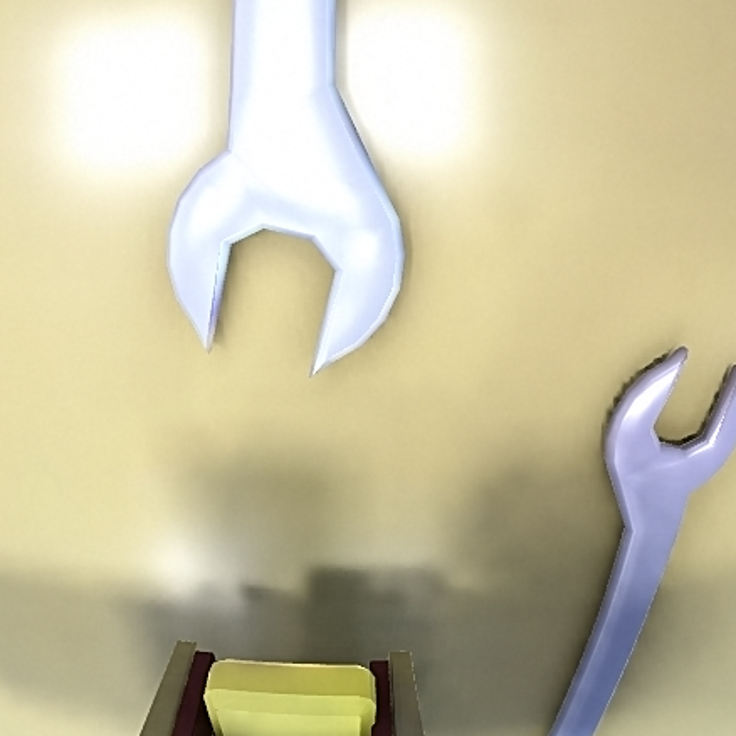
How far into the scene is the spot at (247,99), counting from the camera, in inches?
2.7 in, roughly.
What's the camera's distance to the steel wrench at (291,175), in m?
It's about 0.072 m away.
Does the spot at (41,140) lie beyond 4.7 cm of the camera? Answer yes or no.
Yes.
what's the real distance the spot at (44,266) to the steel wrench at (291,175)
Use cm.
Somewhere around 4.4 cm.
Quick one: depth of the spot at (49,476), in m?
I'd estimate 0.096 m.
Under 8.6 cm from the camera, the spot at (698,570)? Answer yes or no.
No.
